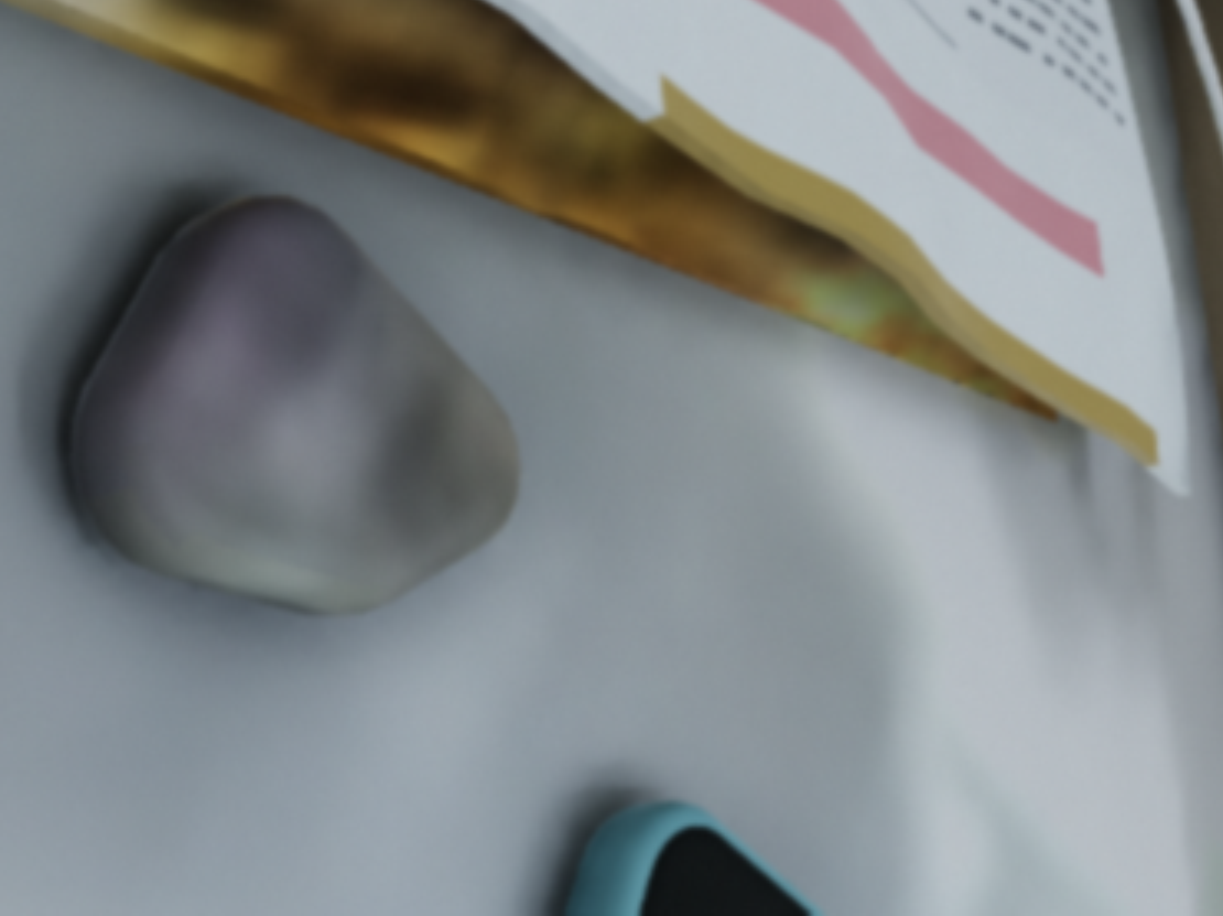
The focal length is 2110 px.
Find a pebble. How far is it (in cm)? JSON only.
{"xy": [249, 441], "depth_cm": 18.2}
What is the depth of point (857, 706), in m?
0.259
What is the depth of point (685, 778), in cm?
23.1
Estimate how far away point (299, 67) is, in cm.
20.6
